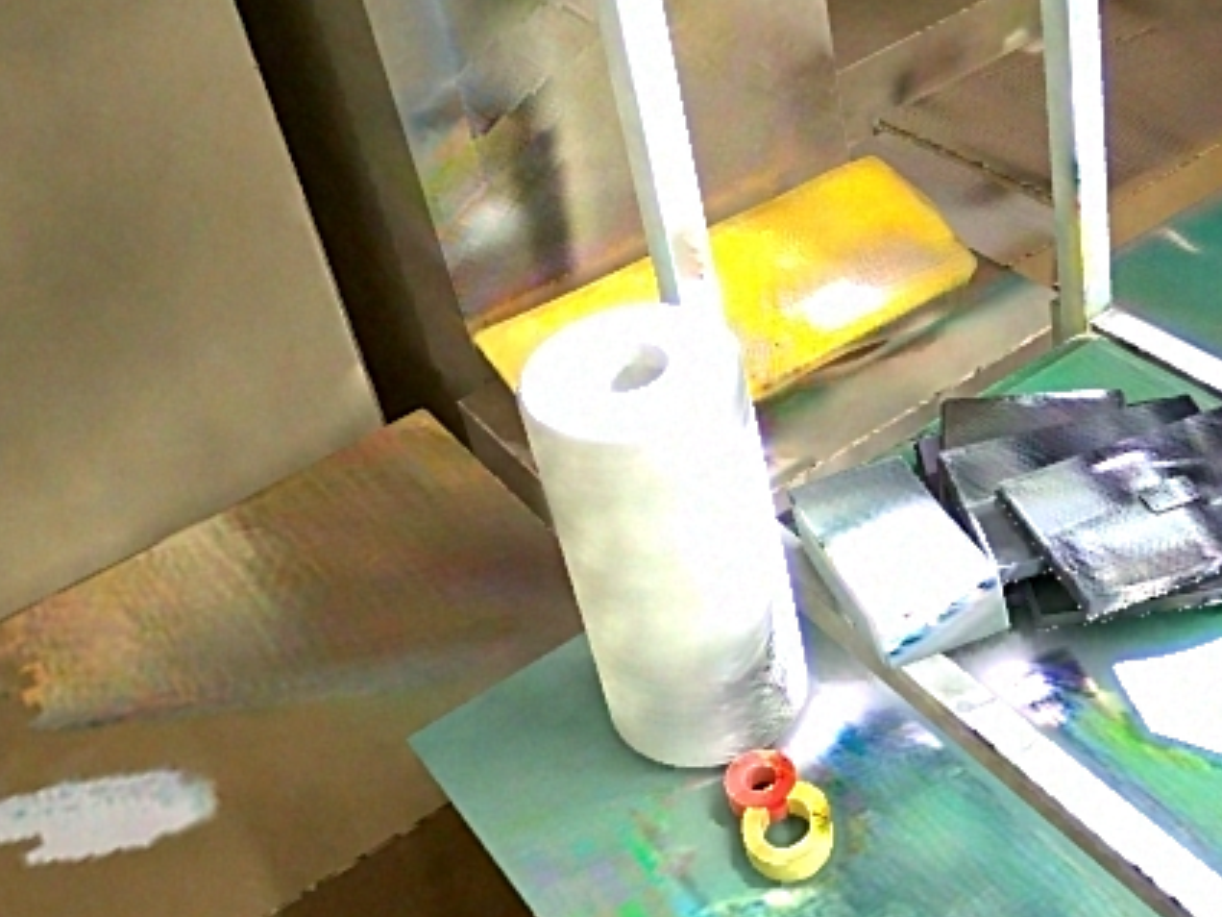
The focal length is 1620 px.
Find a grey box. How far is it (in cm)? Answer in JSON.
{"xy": [926, 572], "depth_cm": 127.4}
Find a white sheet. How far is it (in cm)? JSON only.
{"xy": [1206, 719], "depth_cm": 119.0}
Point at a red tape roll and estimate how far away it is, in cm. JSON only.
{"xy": [770, 765], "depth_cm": 120.9}
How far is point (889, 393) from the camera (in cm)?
187.6
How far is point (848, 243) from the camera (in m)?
1.974
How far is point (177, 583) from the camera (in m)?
1.794
